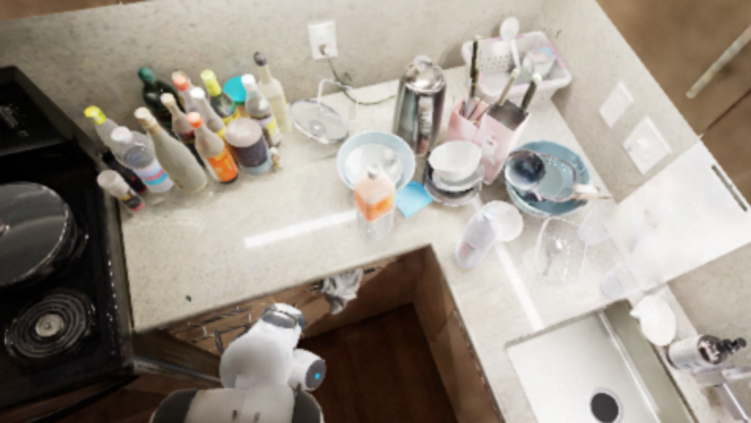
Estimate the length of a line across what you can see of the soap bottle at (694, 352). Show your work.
True size ≈ 20.5 cm
Opposite edges: (666, 358), (745, 343)
Apparent size = sqrt((745 - 666)^2 + (358 - 343)^2) = 80 px
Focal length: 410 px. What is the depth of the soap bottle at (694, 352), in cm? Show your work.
Distance from the camera = focal length * true size / apparent size = 410 * 20.5 / 80 = 105.1 cm
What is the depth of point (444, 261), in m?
1.158
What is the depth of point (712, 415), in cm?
105.7
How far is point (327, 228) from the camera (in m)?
1.165
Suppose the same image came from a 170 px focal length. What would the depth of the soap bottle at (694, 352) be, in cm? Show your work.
Distance from the camera = focal length * true size / apparent size = 170 * 20.5 / 80 = 43.6 cm
